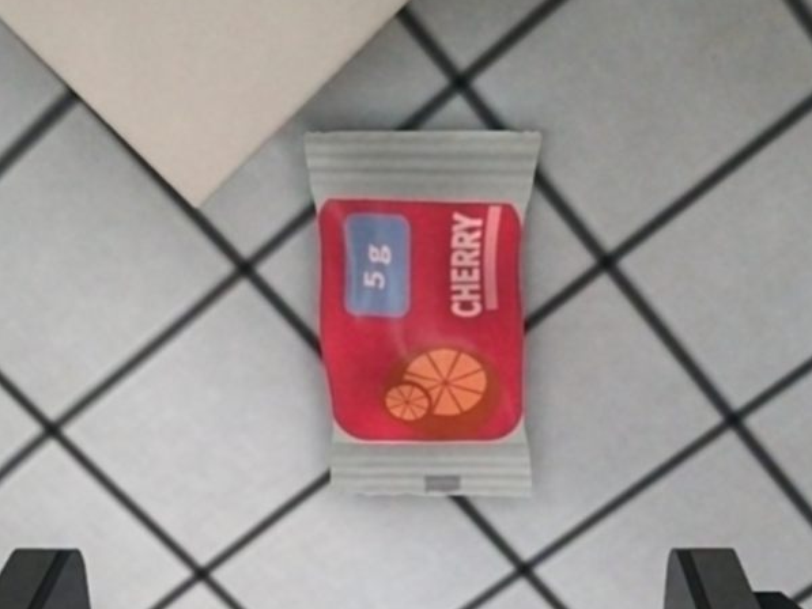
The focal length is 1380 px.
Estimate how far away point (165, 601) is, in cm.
26.4
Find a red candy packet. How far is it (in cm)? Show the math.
Pixel: (449, 230)
Edges: (422, 130), (422, 496)
Size in the image = 496 − 130 = 366 px
Physical size ≈ 6.4 cm
Distance = focal length × physical size / size in the image = 1380 × 6.4 / 366 = 24.1 cm
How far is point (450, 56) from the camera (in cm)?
21.9
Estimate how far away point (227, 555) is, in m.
0.260
